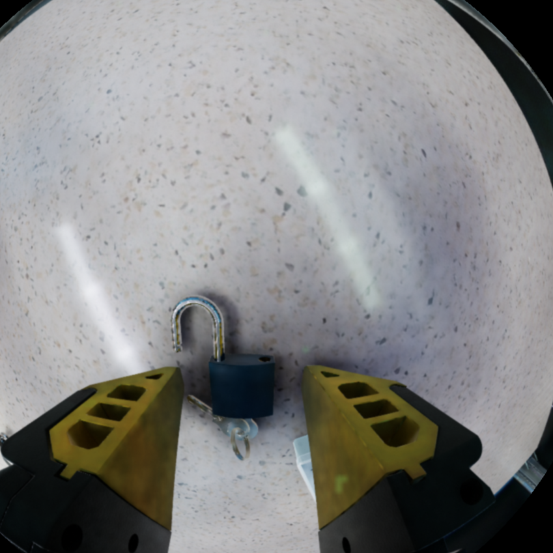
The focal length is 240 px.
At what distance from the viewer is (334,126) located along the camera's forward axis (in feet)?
0.294

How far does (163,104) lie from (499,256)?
19.7 cm

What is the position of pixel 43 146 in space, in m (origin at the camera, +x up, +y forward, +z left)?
(0.072, 0.073, 0.121)

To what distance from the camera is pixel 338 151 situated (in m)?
0.091

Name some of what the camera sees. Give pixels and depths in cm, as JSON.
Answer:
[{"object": "blue padlock", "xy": [249, 377], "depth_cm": 8.2}, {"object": "keys", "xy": [233, 425], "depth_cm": 8.9}]

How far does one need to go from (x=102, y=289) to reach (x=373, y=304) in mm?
116

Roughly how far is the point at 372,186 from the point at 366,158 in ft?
0.042

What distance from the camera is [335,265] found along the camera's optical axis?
94mm

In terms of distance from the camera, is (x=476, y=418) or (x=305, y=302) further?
(x=476, y=418)

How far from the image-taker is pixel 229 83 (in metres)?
0.083

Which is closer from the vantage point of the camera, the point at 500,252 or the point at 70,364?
the point at 70,364

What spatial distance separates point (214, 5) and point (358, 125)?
0.115m

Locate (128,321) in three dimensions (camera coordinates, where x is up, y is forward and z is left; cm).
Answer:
(-1.9, 8.7, 6.2)

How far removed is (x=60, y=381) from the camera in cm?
8.5

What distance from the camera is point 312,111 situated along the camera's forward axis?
88mm

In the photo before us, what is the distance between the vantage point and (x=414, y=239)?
0.320 feet

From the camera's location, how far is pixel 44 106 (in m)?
0.070
